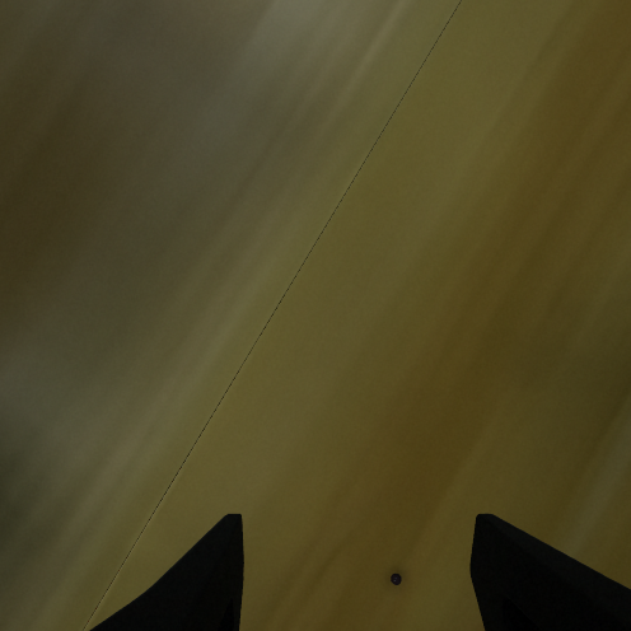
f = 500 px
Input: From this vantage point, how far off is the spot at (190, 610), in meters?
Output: 0.055 meters, roughly.
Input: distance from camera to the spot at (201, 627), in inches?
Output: About 2.3 inches.
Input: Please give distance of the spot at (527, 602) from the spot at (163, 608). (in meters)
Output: About 0.053 meters apart.
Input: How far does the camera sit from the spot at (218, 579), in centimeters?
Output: Roughly 6.8 centimeters.
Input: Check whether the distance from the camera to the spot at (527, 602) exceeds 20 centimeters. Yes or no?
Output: no
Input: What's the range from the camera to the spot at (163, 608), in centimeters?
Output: Approximately 5.5 centimeters.
